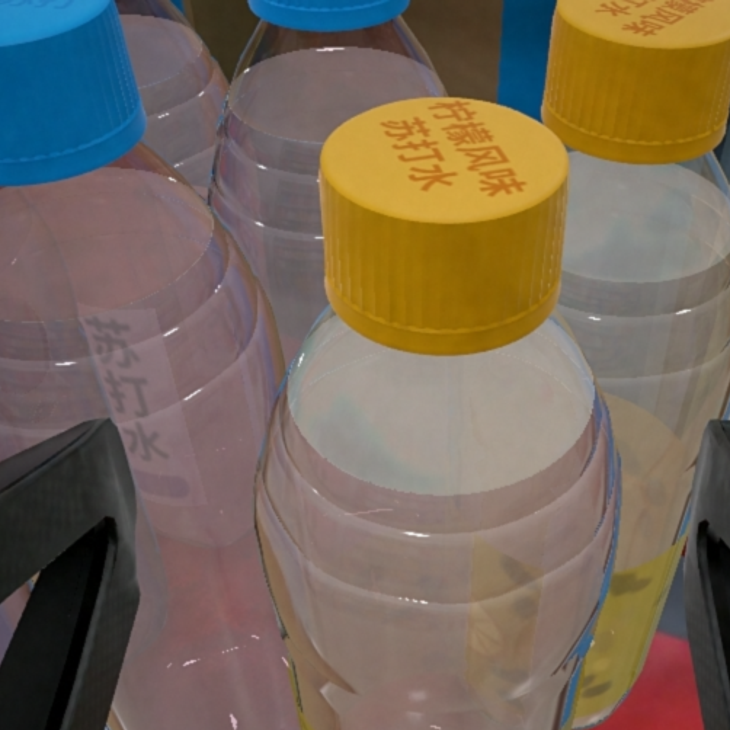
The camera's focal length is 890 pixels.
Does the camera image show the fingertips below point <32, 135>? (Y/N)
Y.
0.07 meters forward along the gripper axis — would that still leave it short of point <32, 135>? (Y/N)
N
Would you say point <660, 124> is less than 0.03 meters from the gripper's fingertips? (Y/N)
N
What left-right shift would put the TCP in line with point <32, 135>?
My estimate is 0.051 meters to the left.
